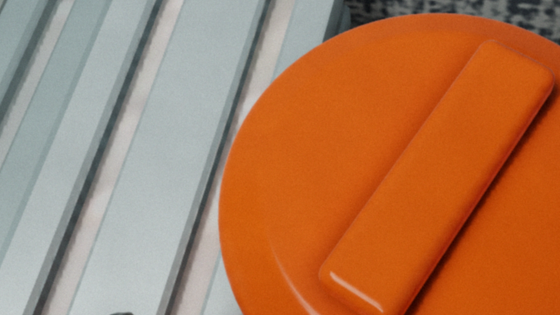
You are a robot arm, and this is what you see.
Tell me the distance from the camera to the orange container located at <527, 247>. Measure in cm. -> 10.6 centimeters
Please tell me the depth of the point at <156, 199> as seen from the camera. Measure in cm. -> 19.5 centimeters
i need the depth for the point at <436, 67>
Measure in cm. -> 12.0 centimeters
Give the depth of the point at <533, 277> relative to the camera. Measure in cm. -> 10.4 centimeters
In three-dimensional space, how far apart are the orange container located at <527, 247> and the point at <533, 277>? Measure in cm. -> 0.4 centimeters
